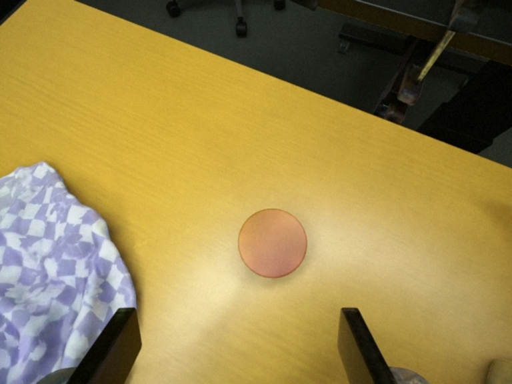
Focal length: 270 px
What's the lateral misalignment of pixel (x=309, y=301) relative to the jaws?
Right 54 mm.
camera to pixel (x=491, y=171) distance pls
268 mm.
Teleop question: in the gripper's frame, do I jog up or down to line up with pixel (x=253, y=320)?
Down.
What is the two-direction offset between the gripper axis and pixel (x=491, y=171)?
Right 239 mm, up 30 mm.
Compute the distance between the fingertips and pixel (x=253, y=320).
117 mm.
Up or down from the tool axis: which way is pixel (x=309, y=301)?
Down.
